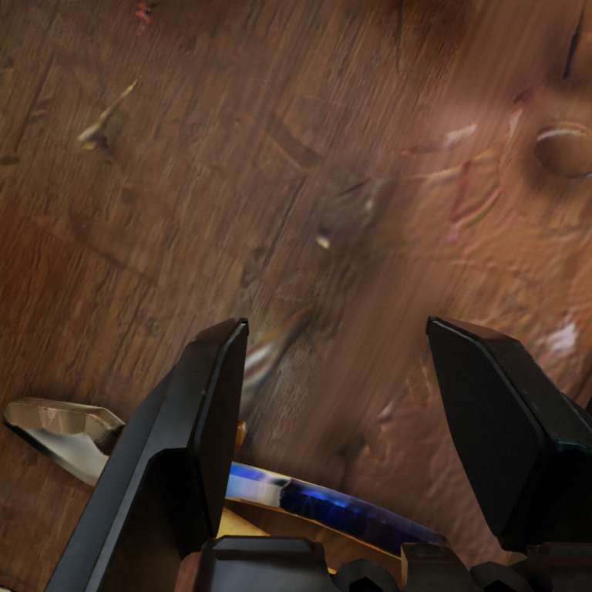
Input: I need the actual distance from the yellow blue pliers at pixel 364,530 to pixel 149,401, not the on-screen one.
A: 0.126 meters B: 0.076 meters C: 0.351 meters D: 0.211 meters
Output: A
Input: i need the depth for the yellow blue pliers at pixel 364,530
A: 0.159 meters B: 0.338 meters
Output: A
Input: What's the depth to pixel 462,324?
A: 0.094 meters B: 0.203 meters C: 0.438 meters D: 0.043 meters
Output: A
Input: In three-dimensional space, how far apart are pixel 509,423 and pixel 45,452?
A: 0.367 meters B: 0.742 meters C: 0.182 meters D: 1.498 meters
Output: C
Input: Please verify whether the lens is less than 0.038 meters from pixel 155,460.
A: Yes B: No
Output: B
Input: what depth is pixel 486,502 at
A: 0.074 meters B: 0.044 meters
Output: A
Input: Pixel 462,324 and pixel 155,460: distance?
A: 0.043 meters B: 0.073 meters
Output: B
Input: What's the distance to pixel 45,452 from the camera position?
A: 1.598 meters B: 0.355 meters C: 0.753 meters D: 0.167 meters
Output: D
